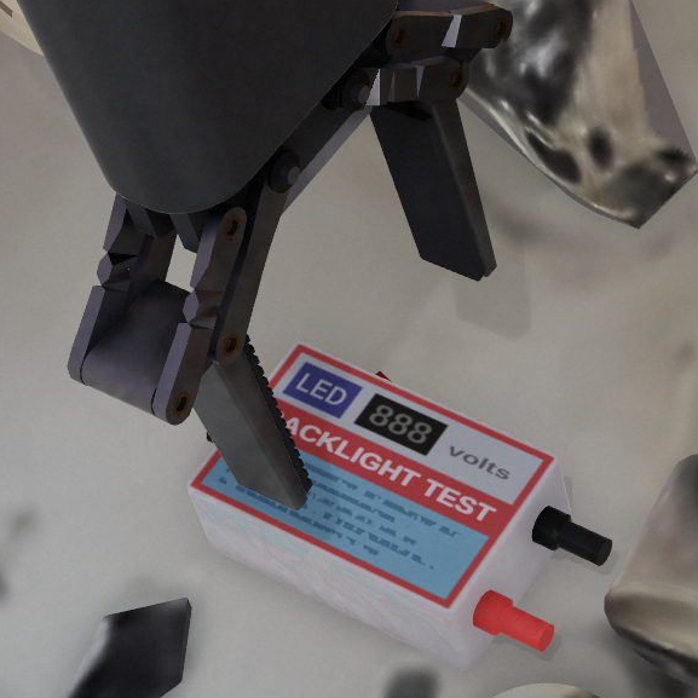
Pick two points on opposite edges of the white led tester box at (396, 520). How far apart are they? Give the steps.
True size ≈ 6.3 cm
Edge pixels: (350, 616), (451, 408)
Size in pixels = √((451 − 350)² + (616 − 408)²) = 231 px
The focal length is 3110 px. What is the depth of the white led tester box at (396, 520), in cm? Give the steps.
Depth = focal length × true size ÷ size in pixels = 3110 × 6.3 ÷ 231 = 84.8 cm
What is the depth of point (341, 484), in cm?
84.8
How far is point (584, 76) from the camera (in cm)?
93.3
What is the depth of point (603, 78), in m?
0.937
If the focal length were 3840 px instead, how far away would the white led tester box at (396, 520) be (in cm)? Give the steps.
Depth = focal length × true size ÷ size in pixels = 3840 × 6.3 ÷ 231 = 104.7 cm
